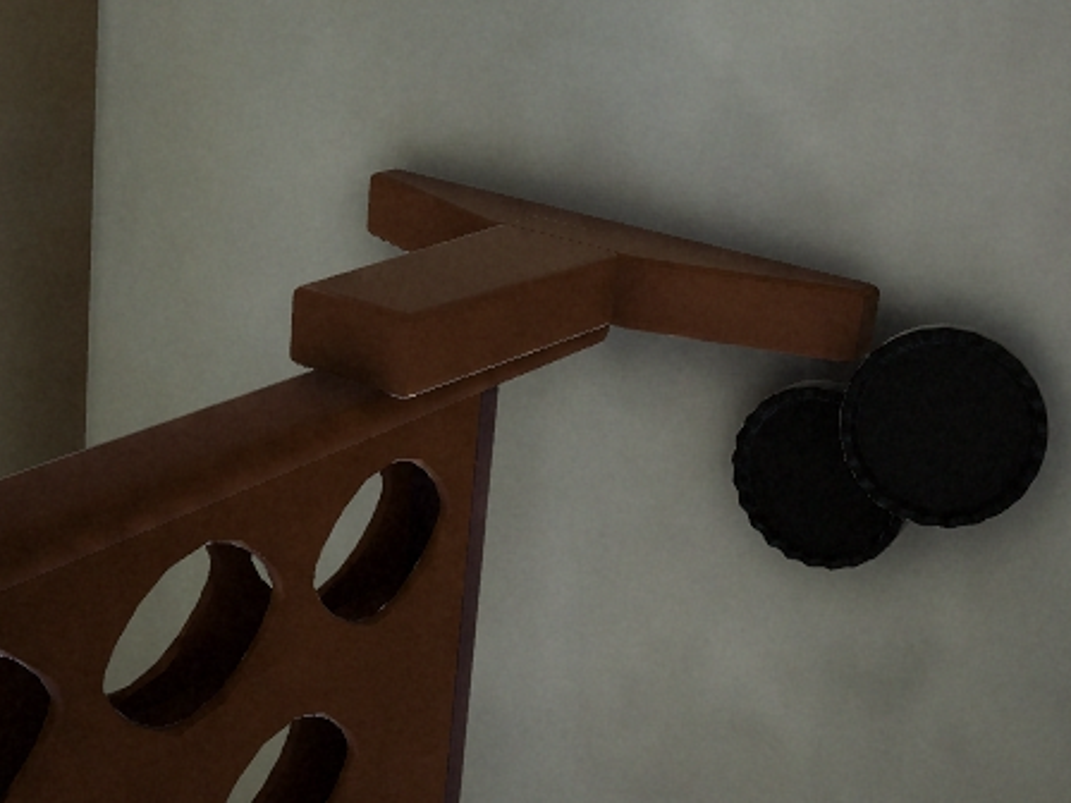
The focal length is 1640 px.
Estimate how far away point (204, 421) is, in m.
0.212
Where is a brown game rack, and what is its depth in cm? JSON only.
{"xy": [17, 581], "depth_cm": 17.9}
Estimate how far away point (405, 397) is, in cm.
22.8
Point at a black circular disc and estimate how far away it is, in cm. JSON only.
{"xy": [935, 450], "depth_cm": 25.4}
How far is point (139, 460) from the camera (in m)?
0.199
